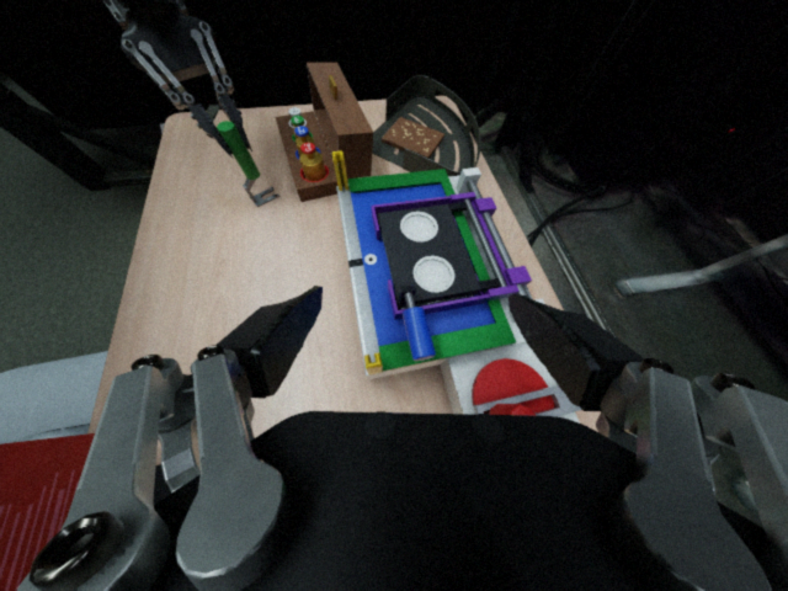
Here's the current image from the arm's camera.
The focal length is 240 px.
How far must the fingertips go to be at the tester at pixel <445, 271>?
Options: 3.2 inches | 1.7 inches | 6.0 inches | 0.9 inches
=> 6.0 inches
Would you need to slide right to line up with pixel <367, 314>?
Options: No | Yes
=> No
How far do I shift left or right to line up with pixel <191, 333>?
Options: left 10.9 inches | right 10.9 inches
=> left 10.9 inches
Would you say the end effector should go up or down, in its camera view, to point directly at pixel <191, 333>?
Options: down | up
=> down
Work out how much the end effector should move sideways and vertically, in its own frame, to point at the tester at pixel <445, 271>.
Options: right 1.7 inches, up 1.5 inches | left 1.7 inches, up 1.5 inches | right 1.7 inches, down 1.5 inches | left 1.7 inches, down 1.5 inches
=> right 1.7 inches, down 1.5 inches
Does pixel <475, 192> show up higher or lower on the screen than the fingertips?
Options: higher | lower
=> higher
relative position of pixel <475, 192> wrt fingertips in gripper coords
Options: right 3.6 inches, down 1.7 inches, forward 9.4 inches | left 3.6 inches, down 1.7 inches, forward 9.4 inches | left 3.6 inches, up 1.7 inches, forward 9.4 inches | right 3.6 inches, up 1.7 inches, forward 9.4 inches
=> right 3.6 inches, up 1.7 inches, forward 9.4 inches
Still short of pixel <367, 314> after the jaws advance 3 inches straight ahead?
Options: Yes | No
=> Yes
